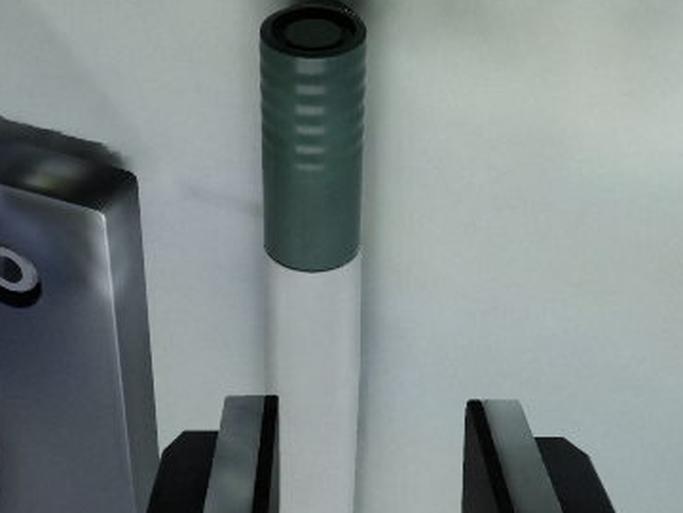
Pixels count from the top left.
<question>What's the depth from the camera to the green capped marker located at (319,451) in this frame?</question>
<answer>23.7 centimetres</answer>
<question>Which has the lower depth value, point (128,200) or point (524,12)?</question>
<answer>point (524,12)</answer>
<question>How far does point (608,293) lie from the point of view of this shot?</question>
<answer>21.2 centimetres</answer>
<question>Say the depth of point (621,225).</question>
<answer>20.2 centimetres</answer>
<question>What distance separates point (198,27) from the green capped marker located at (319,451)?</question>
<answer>8.5 centimetres</answer>
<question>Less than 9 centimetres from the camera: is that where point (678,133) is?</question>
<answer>no</answer>
